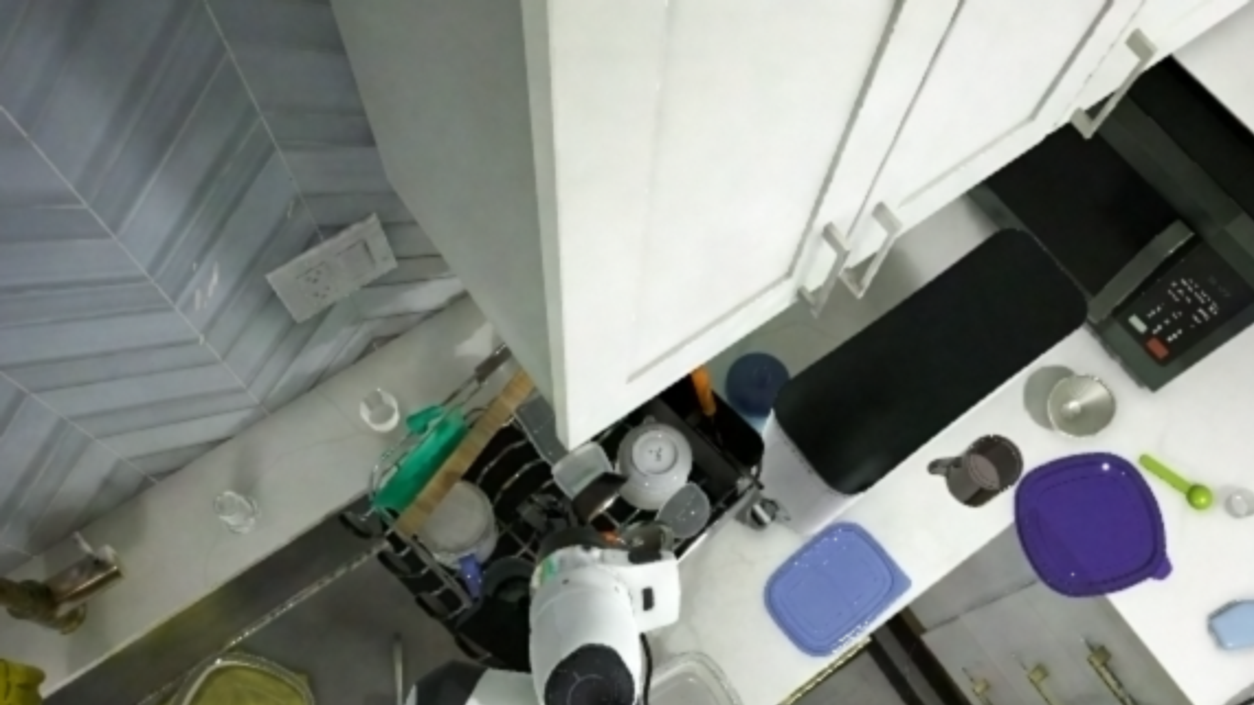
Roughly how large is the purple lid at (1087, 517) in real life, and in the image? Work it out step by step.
Actual size: about 17.7 cm
Edge pixels: (1072, 454), (1106, 593)
Size in pixels = sqrt((1106 - 1072)^2 + (593 - 454)^2) = 143 px
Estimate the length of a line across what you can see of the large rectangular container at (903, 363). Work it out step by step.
Actual size: about 13.5 cm
Edge pixels: (891, 308), (969, 410)
Size in pixels = sqrt((969 - 891)^2 + (410 - 308)^2) = 128 px
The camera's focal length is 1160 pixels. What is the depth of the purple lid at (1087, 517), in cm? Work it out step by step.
Distance = focal length * actual size / size in pixels = 1160 * 17.7 / 143 = 143.6 cm
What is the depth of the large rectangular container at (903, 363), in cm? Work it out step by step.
Distance = focal length * actual size / size in pixels = 1160 * 13.5 / 128 = 122.3 cm
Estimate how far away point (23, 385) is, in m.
1.039
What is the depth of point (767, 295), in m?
1.022
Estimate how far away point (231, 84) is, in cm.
88.9
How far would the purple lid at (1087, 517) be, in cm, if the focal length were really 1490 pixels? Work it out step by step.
Distance = focal length * actual size / size in pixels = 1490 * 17.7 / 143 = 184.4 cm
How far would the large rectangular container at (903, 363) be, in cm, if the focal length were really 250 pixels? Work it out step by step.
Distance = focal length * actual size / size in pixels = 250 * 13.5 / 128 = 26.4 cm
